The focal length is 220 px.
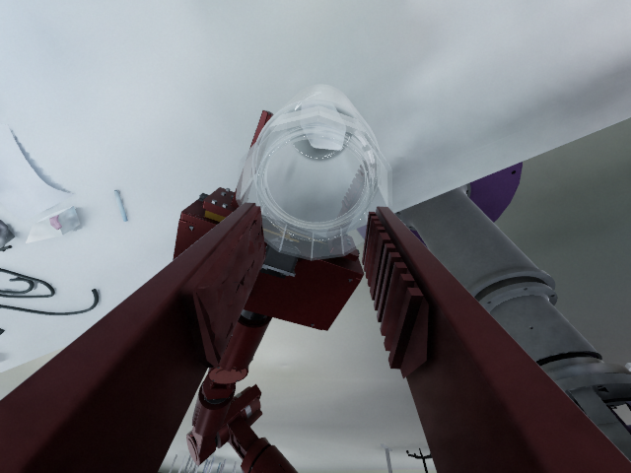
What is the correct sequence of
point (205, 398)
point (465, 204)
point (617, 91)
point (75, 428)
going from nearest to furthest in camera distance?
point (75, 428) → point (617, 91) → point (205, 398) → point (465, 204)

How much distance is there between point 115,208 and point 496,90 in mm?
485

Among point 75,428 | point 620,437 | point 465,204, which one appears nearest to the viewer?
point 75,428

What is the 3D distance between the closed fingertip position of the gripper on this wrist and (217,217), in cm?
12.2

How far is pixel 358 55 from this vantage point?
200 mm

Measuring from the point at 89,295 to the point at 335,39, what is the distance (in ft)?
2.017

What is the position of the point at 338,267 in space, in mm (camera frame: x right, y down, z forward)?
(21, 28, 194)

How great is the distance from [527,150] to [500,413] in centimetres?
33.5

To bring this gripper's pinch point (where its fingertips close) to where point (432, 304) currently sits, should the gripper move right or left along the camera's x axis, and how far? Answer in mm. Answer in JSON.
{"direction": "right", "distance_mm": 19}

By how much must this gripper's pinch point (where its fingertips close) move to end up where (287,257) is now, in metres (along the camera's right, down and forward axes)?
(-0.020, 0.016, 0.076)

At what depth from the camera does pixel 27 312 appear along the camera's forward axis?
493 millimetres

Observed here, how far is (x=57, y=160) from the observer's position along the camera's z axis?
0.271 metres

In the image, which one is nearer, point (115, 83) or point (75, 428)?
point (75, 428)

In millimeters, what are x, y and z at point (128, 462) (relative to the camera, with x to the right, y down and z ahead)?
(-23, 28, 27)

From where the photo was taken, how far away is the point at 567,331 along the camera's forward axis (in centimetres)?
33.9

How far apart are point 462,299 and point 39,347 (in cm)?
101.0

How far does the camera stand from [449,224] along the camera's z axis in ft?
1.832

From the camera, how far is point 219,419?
0.384 meters

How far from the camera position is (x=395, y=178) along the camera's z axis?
0.271 metres

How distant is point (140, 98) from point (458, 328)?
0.323m

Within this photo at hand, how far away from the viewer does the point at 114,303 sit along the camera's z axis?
45.7cm

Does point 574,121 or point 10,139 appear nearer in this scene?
point 574,121

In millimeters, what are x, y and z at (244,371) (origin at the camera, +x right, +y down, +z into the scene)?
(-96, 181, 291)

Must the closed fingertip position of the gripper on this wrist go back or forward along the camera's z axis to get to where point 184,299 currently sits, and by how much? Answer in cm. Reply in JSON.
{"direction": "back", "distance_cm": 4.2}

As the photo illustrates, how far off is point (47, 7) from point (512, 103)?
0.435m

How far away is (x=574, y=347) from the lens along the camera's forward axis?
320mm

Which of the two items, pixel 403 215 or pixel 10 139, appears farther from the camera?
pixel 403 215
